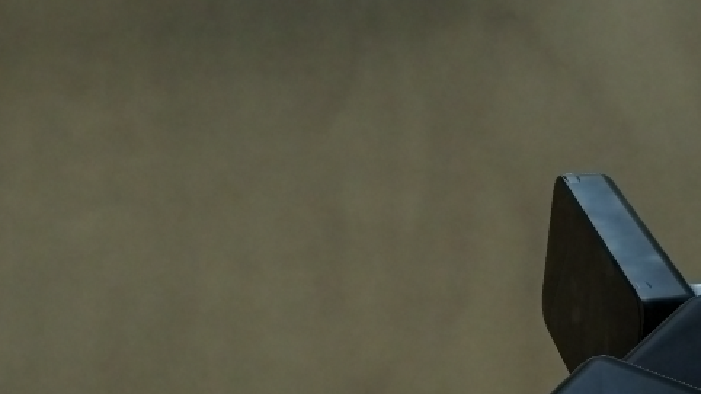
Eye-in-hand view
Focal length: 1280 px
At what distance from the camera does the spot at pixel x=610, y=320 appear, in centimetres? Approximately 14.8 cm
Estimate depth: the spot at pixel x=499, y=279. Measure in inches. Approximately 10.8 in
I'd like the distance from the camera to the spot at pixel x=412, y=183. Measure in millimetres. Approximately 290 mm
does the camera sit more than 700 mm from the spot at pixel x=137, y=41 No
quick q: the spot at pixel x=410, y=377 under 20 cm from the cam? No
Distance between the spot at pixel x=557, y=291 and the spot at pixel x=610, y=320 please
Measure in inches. Approximately 0.9 in
